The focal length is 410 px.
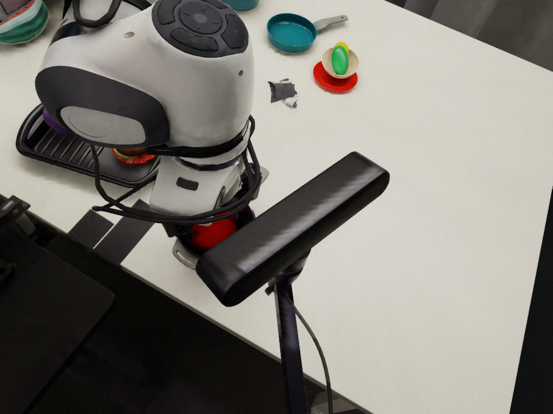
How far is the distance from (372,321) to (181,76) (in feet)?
1.57

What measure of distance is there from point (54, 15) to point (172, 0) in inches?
29.36

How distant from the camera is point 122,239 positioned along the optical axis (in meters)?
0.64

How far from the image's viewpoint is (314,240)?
0.31 meters

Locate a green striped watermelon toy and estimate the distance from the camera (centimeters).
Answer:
(25, 25), 78.8 centimeters

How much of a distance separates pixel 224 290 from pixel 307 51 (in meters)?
0.77

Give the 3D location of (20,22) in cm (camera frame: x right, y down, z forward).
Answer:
(-49.2, -35.6, 78.1)

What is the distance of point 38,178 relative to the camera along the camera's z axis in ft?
2.22

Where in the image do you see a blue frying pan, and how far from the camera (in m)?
(299, 39), 0.927 m

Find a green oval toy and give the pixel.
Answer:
(337, 58)

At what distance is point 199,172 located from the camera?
400mm

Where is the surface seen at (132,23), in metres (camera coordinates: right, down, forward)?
(-0.107, -0.136, 0.302)

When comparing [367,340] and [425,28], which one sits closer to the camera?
[367,340]

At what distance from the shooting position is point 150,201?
0.39 m

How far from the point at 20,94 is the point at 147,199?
337mm

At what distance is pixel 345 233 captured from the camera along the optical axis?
0.70 m

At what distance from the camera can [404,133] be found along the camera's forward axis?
825 mm

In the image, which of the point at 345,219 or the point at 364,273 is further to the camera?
the point at 364,273

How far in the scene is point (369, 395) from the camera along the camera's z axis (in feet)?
1.88
